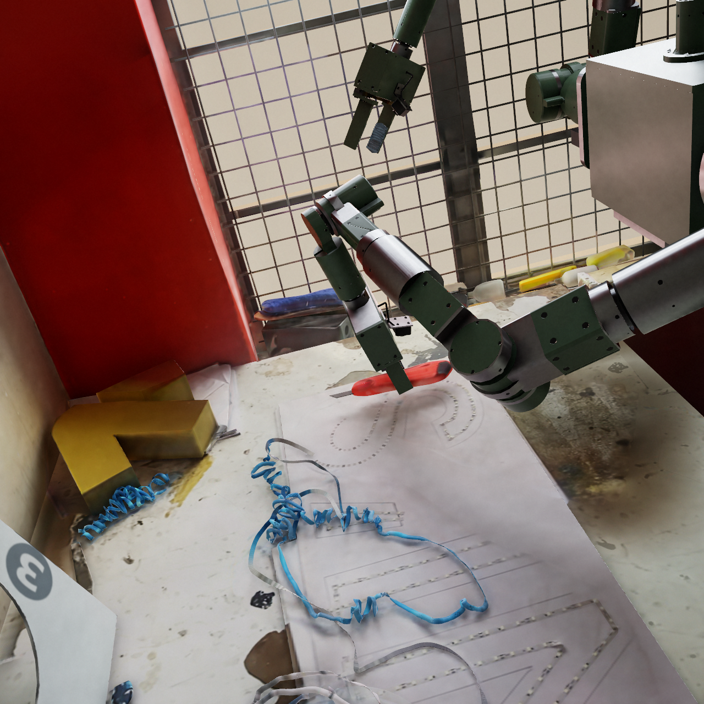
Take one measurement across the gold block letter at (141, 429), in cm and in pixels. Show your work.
Physical size ≈ 21.8 cm
Edge pixels: (68, 468), (200, 399)
Size in pixels = √((200 - 68)² + (468 - 399)²) = 149 px
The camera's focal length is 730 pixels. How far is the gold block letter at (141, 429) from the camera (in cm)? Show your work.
Depth = focal length · physical size / size in pixels = 730 · 21.8 / 149 = 106.8 cm
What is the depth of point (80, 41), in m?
1.075
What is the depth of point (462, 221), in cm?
146.9
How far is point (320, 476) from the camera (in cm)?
101.9
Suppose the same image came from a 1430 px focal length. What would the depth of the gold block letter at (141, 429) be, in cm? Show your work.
Depth = focal length · physical size / size in pixels = 1430 · 21.8 / 149 = 209.2 cm
